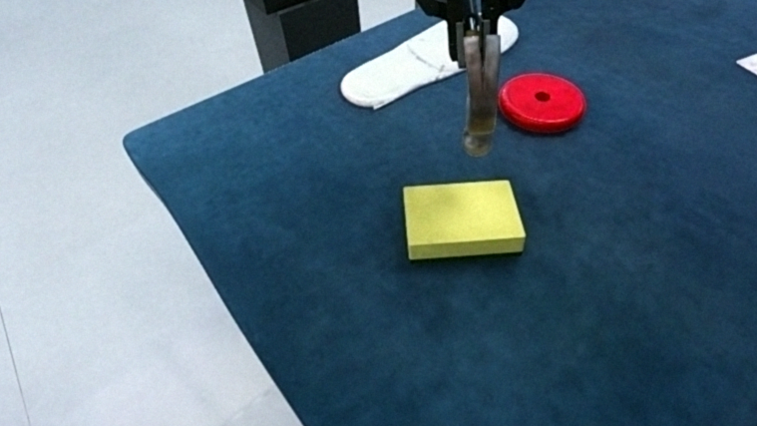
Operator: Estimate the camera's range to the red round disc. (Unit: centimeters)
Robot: 53.4 centimeters
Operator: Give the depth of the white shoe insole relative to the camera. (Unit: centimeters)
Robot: 58.5 centimeters
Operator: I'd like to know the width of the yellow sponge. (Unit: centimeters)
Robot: 9.7 centimeters
